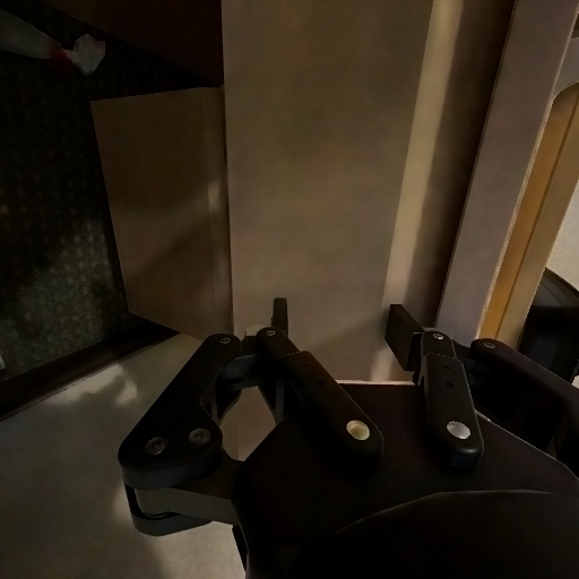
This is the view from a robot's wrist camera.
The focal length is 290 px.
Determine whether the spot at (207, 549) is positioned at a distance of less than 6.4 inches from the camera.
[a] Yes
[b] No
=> b
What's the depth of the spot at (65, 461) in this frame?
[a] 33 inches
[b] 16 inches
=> b
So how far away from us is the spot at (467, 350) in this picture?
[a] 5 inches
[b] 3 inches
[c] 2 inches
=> a
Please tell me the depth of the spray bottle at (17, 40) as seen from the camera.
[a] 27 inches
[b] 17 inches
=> b
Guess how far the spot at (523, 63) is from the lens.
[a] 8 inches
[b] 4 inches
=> b
